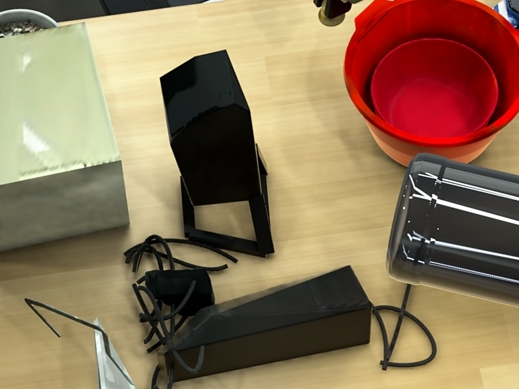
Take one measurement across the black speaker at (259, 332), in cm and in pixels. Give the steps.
Physical size ≈ 16.2 cm
Edges: (157, 363), (368, 300)
Apparent size = √((368 − 157)² + (363 − 300)²) = 220 px
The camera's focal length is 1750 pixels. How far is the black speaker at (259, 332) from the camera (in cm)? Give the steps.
Depth = focal length × physical size / apparent size = 1750 × 16.2 / 220 = 128.9 cm
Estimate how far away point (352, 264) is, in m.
1.364
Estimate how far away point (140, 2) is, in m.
2.596
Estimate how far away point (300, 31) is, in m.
1.479
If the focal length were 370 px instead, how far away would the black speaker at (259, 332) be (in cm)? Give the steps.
Depth = focal length × physical size / apparent size = 370 × 16.2 / 220 = 27.2 cm
